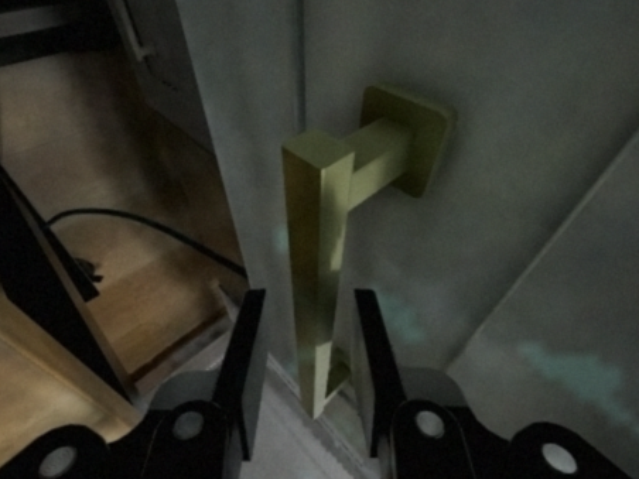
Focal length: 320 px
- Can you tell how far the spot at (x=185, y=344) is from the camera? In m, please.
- About 1.332 metres from the camera.
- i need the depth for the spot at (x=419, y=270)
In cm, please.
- The camera is 8.9 centimetres from the spot at (x=419, y=270).
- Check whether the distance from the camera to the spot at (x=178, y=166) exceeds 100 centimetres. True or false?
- False.
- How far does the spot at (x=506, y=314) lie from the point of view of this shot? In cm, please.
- 7.0 centimetres or so.
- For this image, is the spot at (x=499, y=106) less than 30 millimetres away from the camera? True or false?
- False.
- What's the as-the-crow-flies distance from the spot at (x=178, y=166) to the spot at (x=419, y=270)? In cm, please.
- ~72.9 centimetres
